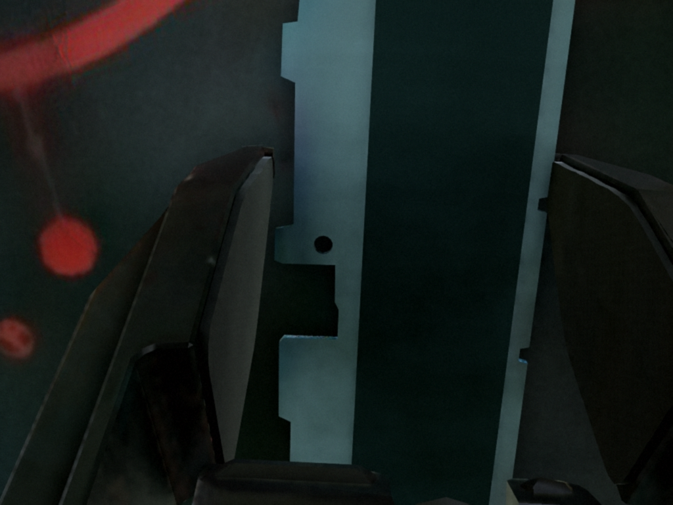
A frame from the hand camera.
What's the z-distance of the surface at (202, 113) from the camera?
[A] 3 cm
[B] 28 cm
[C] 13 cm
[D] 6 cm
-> [C]
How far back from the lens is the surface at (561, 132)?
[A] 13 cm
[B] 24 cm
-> [A]
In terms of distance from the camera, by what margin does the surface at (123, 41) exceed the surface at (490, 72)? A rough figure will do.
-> 3 cm
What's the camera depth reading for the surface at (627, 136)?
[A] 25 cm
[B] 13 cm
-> [B]
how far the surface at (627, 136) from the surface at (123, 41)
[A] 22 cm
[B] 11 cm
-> [B]
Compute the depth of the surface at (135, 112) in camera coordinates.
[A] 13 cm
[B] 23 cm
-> [A]
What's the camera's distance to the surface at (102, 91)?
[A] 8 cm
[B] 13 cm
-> [B]
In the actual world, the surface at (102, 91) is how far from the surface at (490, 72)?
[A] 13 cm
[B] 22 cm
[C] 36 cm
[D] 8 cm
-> [D]
